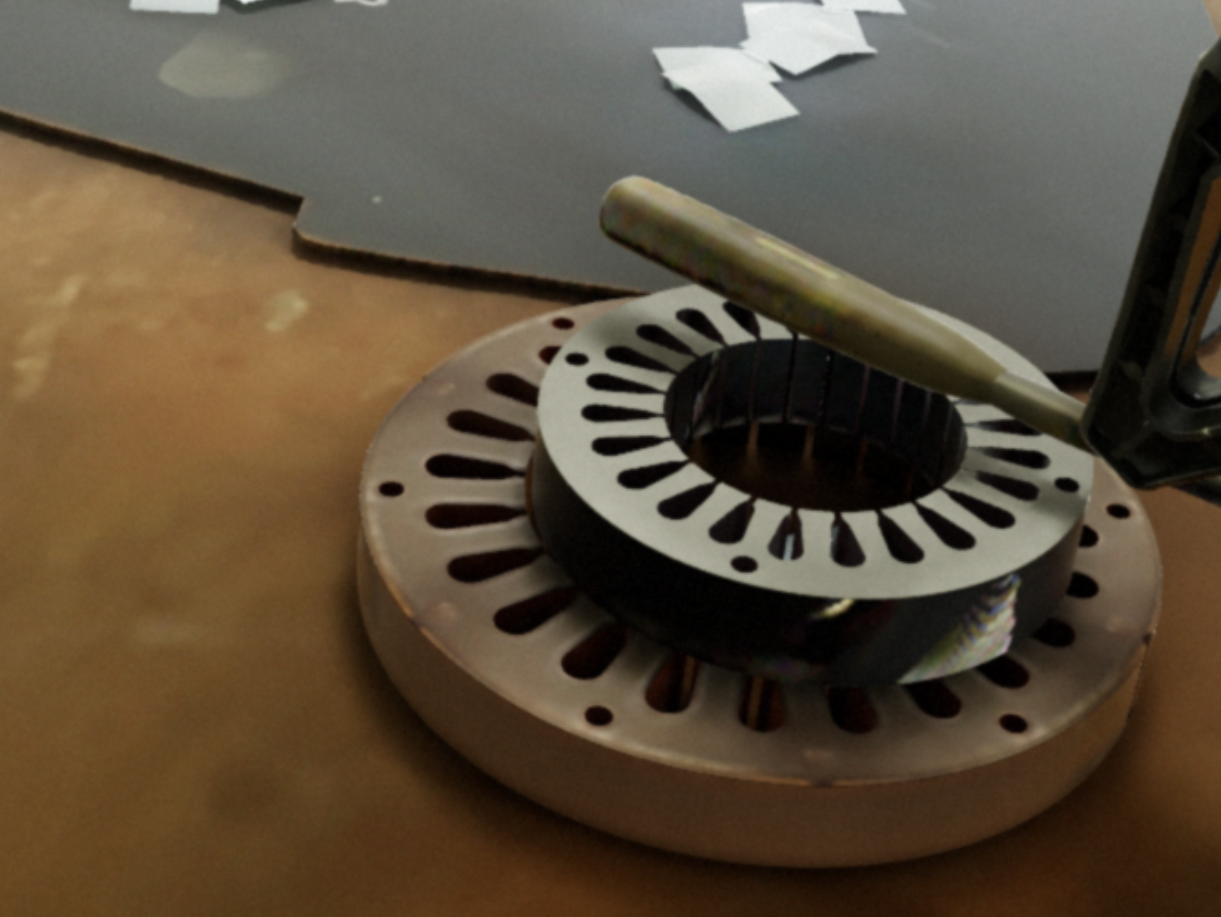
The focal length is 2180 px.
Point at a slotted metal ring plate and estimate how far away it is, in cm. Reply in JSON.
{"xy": [709, 354], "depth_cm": 35.9}
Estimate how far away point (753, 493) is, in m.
0.384
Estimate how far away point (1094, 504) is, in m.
0.362
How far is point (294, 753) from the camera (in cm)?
31.7
